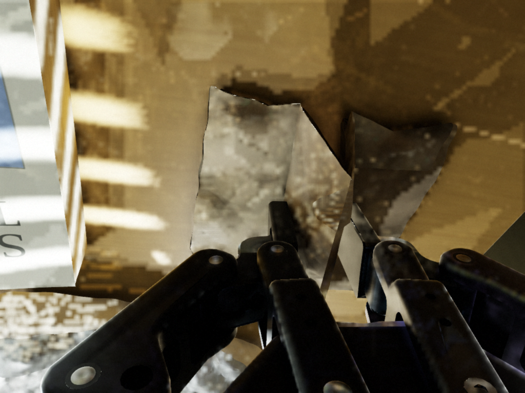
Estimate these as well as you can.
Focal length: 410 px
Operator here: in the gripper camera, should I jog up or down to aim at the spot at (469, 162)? Up
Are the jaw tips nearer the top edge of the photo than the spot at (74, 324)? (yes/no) Yes
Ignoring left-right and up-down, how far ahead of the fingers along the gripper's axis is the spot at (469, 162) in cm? About 0.6 cm
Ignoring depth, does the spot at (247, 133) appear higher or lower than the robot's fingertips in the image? Higher
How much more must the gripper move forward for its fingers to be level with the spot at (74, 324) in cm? About 1.6 cm
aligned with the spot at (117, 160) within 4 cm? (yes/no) No
